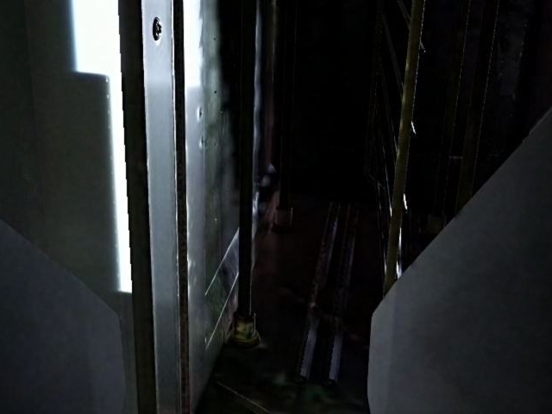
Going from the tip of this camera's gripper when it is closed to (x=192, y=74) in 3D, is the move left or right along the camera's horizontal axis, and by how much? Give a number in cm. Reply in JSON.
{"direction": "left", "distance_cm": 2.5}

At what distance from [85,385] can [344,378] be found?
10.91 inches

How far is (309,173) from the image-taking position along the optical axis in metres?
0.539

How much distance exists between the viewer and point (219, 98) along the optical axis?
1.081ft

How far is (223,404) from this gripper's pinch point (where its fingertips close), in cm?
23.9

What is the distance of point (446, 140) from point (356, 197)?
0.102 meters

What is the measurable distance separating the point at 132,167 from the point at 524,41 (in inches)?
13.48

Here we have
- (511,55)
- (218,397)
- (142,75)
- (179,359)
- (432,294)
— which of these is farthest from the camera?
(511,55)

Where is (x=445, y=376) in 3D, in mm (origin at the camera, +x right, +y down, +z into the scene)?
(13, 13, 55)

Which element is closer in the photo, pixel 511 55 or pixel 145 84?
pixel 145 84

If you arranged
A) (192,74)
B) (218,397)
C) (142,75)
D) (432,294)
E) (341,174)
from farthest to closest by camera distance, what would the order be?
(341,174) → (218,397) → (192,74) → (142,75) → (432,294)

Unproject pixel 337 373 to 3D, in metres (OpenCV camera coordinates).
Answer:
(0.028, 0.076, 0.342)

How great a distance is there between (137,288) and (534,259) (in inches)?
8.30

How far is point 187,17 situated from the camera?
24.5cm

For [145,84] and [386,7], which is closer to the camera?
[145,84]

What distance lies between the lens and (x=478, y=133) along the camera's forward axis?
332mm

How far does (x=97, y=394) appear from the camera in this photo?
0.078m

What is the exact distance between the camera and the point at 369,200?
21.19 inches

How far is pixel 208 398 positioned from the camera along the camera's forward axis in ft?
1.060

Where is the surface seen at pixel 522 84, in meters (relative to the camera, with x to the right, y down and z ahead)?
(0.162, -0.081, 0.493)

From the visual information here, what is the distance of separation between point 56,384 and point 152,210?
0.560ft

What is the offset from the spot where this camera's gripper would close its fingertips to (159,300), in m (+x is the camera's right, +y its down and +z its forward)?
(-0.036, 0.014, 0.160)

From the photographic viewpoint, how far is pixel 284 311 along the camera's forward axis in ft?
1.285

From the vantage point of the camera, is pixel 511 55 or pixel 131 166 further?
pixel 511 55

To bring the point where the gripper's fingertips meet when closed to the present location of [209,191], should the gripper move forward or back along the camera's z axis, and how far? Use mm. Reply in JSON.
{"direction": "forward", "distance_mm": 234}

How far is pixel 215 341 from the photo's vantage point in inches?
13.40
